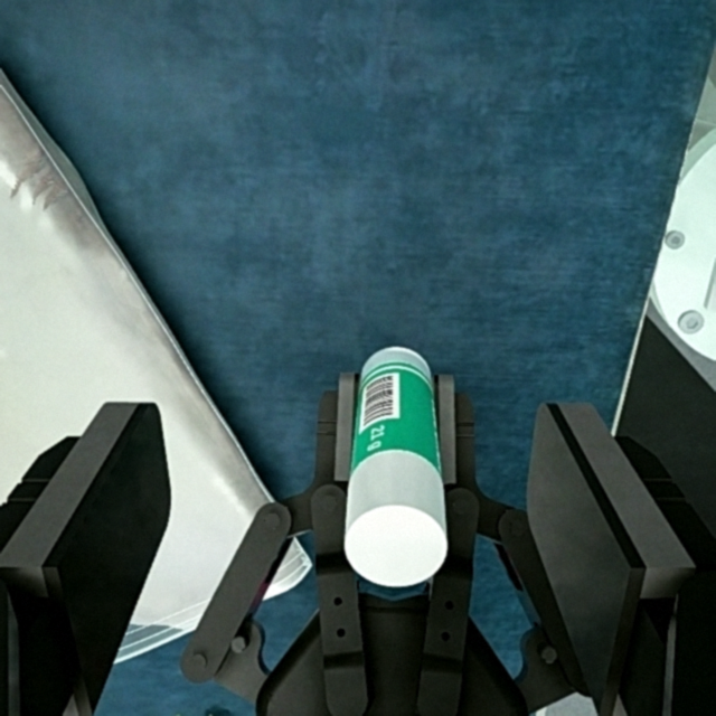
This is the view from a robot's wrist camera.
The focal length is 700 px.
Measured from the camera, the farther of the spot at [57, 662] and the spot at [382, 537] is the spot at [382, 537].
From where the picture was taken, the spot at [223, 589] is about twenty-two centimetres away.
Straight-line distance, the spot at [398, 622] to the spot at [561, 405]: fourteen centimetres.
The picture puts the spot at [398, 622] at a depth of twenty-two centimetres.
